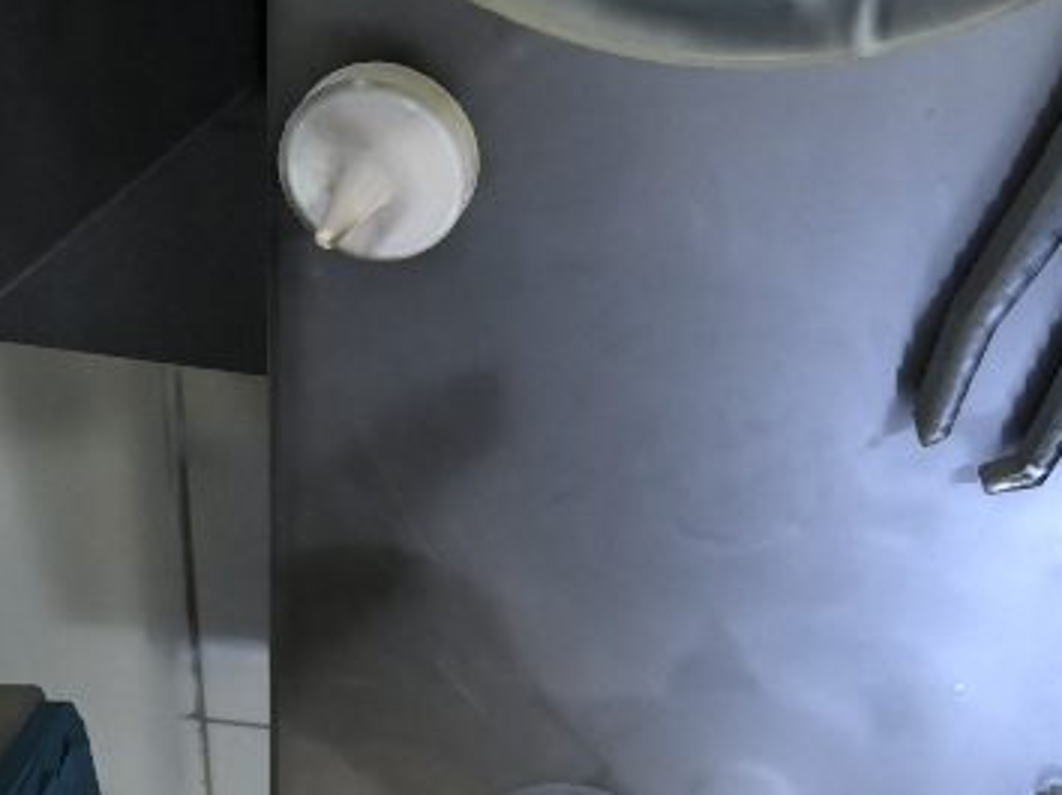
For a two-finger grasp, how wide is the white nozzle cap located at (355, 181)?

1.7 inches

How far from the camera would you say the white nozzle cap located at (355, 181) is?

10.3 inches

